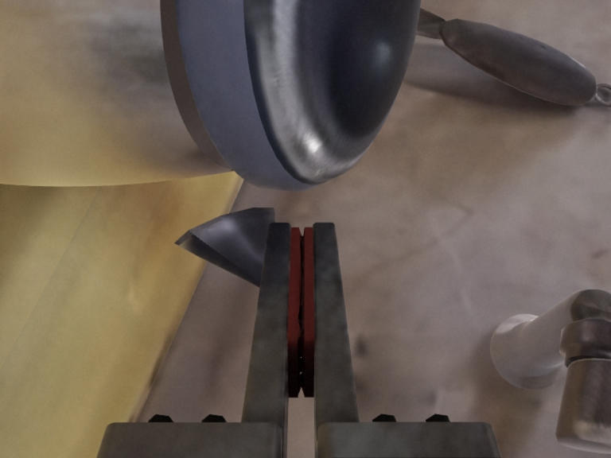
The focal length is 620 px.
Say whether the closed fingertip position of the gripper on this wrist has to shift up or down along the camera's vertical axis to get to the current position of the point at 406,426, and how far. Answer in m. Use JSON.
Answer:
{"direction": "down", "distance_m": 0.022}

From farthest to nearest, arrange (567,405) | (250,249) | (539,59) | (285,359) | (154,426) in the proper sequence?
(539,59) → (567,405) → (250,249) → (285,359) → (154,426)

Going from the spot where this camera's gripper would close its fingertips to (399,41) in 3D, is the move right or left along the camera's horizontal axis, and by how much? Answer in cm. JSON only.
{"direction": "right", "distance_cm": 2.6}

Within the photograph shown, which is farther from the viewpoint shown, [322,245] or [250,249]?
[250,249]

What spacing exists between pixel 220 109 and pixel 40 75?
0.039 metres

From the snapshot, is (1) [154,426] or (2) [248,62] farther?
(2) [248,62]

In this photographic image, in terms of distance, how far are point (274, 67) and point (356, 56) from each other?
0.083 ft

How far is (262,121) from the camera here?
137 mm

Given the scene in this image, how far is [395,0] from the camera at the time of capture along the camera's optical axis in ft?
0.508

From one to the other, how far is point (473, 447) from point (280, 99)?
0.080m

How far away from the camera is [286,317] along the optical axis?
0.407 feet

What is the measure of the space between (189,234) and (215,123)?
0.036 meters

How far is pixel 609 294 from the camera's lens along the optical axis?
0.250 metres

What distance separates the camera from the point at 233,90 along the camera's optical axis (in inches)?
5.14

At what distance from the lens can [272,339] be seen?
0.119 m

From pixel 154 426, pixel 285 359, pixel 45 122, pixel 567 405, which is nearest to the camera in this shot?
pixel 154 426

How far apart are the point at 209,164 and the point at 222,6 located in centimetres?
4.8

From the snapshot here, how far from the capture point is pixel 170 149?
0.150 meters

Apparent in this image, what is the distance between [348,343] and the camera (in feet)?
0.388

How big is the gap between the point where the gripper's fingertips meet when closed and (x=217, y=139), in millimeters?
36

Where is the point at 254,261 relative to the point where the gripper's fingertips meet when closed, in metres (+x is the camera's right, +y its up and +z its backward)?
(-0.013, -0.003, -0.017)

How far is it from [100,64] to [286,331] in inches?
2.66

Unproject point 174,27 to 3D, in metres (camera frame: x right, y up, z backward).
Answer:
(-0.054, 0.083, -0.257)

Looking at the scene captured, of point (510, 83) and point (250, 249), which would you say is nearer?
point (250, 249)

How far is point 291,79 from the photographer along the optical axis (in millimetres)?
133

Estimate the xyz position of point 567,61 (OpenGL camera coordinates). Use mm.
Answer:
(153, 98, -364)

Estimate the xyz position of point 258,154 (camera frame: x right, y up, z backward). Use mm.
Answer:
(-11, 17, -145)
